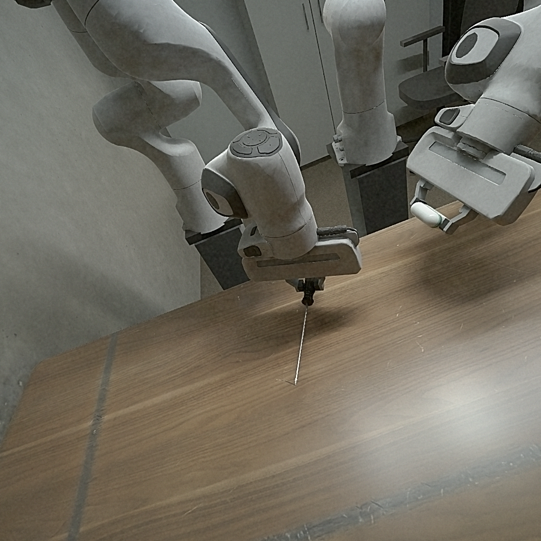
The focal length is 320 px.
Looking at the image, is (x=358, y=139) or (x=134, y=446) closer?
(x=134, y=446)

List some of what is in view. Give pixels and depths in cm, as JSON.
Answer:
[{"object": "white case", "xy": [424, 212], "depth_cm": 49.4}, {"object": "black screwdriver", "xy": [308, 298], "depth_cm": 57.3}]

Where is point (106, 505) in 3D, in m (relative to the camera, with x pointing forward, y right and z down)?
(0.504, -0.255, 0.366)

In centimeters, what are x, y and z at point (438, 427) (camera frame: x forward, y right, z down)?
(43.3, 22.4, 21.0)

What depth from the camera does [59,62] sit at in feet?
4.841

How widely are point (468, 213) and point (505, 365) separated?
0.725ft

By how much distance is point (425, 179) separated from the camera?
1.694ft

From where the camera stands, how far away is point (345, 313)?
60.7 cm

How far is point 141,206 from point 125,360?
123.5 centimetres

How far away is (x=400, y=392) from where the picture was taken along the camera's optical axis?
479mm

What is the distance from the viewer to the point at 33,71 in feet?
4.116

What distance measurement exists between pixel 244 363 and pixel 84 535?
34.2cm

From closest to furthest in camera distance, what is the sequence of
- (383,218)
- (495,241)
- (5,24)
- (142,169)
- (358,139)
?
(495,241), (358,139), (383,218), (5,24), (142,169)

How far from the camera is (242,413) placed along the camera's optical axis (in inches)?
21.11

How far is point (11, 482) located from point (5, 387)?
21.0 cm

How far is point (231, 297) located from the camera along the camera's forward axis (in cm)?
73.6

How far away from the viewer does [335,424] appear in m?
0.478

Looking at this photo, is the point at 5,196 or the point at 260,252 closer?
the point at 260,252
